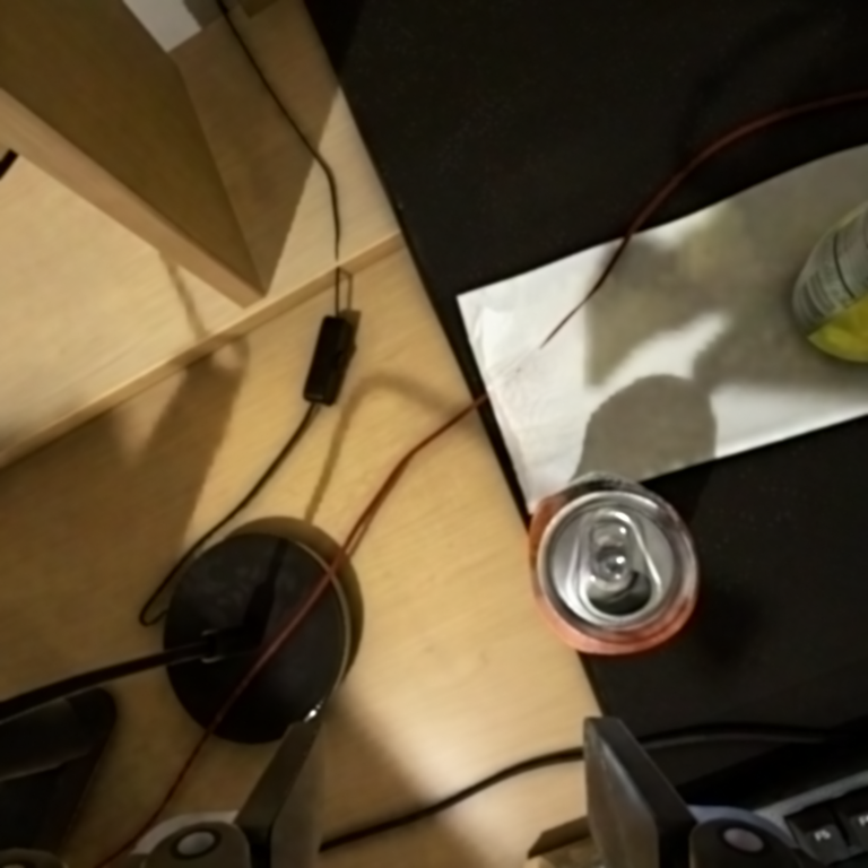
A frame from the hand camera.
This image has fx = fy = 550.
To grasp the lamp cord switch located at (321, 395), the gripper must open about 0.023 m.
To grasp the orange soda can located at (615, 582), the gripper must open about 0.059 m.
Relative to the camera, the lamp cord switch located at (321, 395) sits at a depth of 0.346 m.
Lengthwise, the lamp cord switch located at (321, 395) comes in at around 0.058 m.
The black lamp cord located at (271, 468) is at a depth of 0.358 m.
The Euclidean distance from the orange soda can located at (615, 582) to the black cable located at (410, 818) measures 0.210 m.
